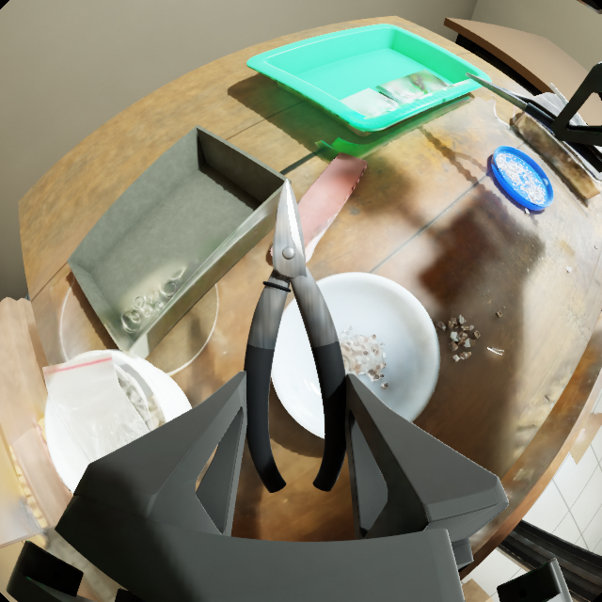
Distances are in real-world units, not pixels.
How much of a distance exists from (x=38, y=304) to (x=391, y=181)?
0.351 metres

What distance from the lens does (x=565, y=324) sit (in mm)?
184

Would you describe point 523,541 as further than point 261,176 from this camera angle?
Yes

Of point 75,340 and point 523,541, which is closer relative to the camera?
point 75,340

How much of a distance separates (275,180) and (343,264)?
0.256 feet

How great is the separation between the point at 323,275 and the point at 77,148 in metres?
0.364

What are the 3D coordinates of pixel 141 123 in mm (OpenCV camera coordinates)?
(-190, -212, 263)

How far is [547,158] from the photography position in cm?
24.3

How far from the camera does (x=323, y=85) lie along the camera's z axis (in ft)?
0.875

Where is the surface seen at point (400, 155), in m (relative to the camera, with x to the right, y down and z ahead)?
(0.092, -0.135, 0.234)

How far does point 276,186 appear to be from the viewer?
0.643 ft

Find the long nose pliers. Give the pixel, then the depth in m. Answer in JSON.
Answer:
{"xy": [503, 92], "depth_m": 0.162}

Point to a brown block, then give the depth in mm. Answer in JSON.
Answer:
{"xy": [546, 143], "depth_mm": 229}

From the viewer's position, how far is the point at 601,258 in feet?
0.667

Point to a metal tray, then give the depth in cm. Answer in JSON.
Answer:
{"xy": [204, 200], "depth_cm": 21.9}

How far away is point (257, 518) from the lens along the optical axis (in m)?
0.152

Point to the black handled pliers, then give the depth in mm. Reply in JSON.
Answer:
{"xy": [325, 367], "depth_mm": 109}

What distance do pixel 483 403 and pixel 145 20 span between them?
1.357 metres

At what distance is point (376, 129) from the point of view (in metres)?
0.197

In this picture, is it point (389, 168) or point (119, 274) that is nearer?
point (119, 274)

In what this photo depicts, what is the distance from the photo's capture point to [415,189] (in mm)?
222

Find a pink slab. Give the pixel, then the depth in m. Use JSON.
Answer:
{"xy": [324, 203], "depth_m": 0.210}
